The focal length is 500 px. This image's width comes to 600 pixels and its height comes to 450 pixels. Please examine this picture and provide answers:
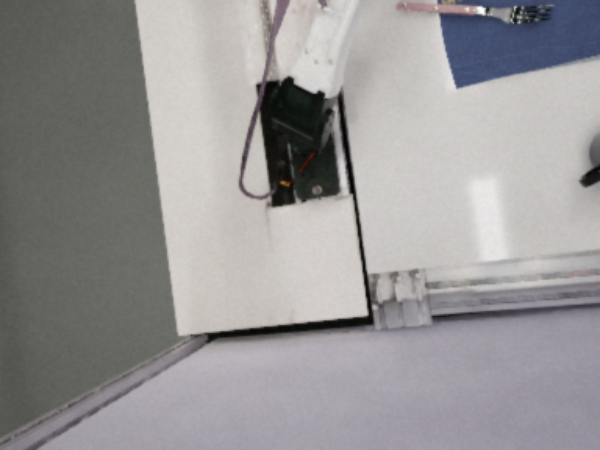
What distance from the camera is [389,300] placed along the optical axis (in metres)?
0.815

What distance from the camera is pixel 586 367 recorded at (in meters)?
0.513

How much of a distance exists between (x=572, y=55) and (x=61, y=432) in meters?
0.821

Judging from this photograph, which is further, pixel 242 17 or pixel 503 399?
pixel 242 17

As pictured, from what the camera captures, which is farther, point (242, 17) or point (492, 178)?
point (242, 17)

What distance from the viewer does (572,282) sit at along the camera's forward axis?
761 millimetres

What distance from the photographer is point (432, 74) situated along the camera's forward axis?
2.581ft

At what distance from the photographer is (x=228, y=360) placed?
2.468 ft

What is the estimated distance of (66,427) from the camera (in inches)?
20.80

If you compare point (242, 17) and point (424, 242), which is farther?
point (242, 17)

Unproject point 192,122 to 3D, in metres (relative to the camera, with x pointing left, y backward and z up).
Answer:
(0.187, -0.867, 0.178)

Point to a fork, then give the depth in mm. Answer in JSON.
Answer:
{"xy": [503, 13], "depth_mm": 760}

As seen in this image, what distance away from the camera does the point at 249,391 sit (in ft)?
1.903

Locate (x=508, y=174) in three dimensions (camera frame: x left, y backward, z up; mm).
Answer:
(-307, -766, 75)

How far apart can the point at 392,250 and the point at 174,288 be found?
0.381 meters

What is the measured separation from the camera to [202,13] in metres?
0.862

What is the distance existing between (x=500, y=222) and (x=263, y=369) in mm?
410

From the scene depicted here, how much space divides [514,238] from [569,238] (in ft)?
0.236
